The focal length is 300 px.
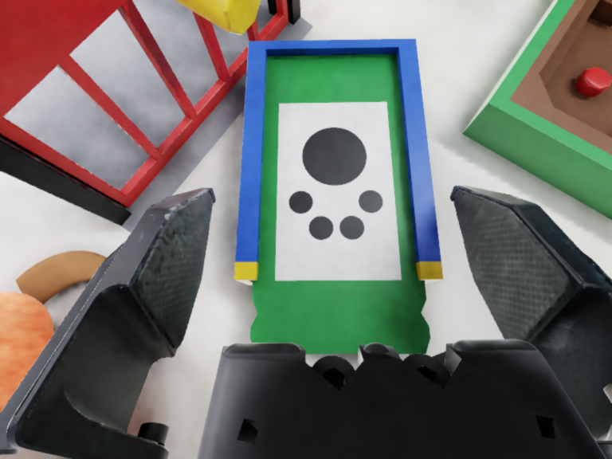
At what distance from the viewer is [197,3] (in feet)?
0.250

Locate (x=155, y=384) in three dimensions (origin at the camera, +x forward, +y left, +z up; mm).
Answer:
(116, 58, -59)

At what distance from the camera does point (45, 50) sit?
0.248 ft

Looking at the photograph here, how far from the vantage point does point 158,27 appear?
159 millimetres

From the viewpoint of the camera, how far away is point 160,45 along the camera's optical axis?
6.12 inches

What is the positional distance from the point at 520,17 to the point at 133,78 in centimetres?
20.2

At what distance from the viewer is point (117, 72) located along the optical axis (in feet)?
0.497

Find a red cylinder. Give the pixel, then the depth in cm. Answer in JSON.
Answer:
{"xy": [601, 78], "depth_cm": 13.8}

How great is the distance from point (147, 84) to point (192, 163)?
0.049m

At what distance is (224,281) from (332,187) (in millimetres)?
59

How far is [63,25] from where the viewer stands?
76mm

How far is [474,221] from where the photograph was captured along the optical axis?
92 mm

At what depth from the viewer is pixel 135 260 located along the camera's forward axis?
6.4 cm

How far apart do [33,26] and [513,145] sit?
16.4cm

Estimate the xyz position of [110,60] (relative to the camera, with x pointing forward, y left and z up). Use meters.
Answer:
(0.153, 0.099, 0.085)

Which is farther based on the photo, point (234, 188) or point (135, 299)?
point (234, 188)

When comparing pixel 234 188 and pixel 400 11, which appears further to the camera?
pixel 400 11

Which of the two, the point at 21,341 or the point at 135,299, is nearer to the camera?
the point at 135,299
